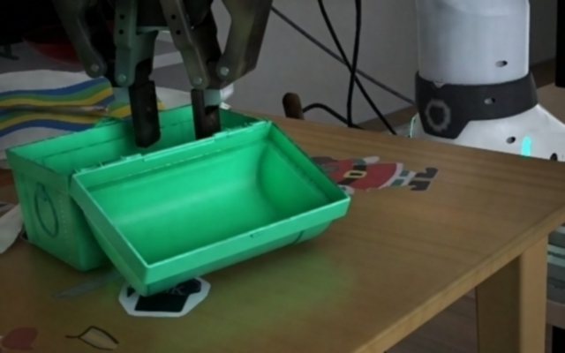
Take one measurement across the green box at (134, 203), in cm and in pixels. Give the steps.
Physical size ≈ 16.9 cm
Edges: (28, 238), (302, 150)
Size in pixels = √((302 − 28)² + (238 − 150)²) = 288 px
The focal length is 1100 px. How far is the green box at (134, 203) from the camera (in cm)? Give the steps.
Depth = focal length × physical size ÷ size in pixels = 1100 × 16.9 ÷ 288 = 64.5 cm
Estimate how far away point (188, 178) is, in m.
0.632
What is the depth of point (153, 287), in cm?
55.8
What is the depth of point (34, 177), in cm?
61.5
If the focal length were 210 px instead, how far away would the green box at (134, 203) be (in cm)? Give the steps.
Depth = focal length × physical size ÷ size in pixels = 210 × 16.9 ÷ 288 = 12.3 cm
